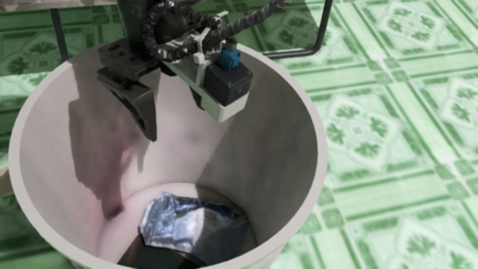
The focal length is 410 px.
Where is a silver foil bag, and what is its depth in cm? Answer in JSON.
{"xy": [164, 226], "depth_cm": 66.0}
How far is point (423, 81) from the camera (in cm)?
95.9
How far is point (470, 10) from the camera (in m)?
1.154
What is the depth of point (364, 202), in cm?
74.3
